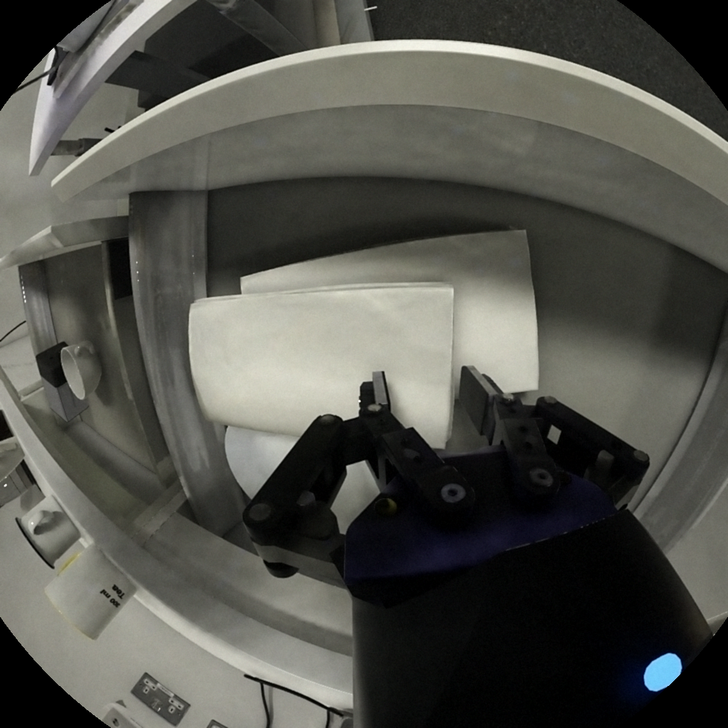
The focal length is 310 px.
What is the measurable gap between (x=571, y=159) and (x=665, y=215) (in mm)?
77

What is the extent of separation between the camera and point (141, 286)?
0.20 metres

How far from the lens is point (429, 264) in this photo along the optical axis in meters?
0.17

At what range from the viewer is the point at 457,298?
0.17 m

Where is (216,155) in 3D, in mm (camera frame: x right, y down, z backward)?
(-76, -108, -119)

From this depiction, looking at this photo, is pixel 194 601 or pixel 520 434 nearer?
pixel 520 434

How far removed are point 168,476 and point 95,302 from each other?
297mm

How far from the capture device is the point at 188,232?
226mm

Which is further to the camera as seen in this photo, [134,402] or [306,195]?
[134,402]

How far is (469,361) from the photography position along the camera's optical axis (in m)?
0.19

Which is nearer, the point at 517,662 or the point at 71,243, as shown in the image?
the point at 517,662

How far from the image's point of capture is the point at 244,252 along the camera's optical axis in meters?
0.24

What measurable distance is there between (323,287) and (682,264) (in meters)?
0.28

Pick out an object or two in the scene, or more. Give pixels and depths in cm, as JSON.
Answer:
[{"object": "white mug", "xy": [59, 528], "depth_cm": 22.2}, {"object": "white teacup", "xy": [86, 370], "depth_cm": 35.5}, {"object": "rectangular container", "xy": [58, 404], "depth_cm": 40.9}]

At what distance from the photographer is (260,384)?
20.5 cm

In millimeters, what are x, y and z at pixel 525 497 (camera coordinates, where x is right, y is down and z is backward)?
(41, 34, -65)

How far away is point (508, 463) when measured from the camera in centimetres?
8.3

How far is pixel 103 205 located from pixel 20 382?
0.95 m
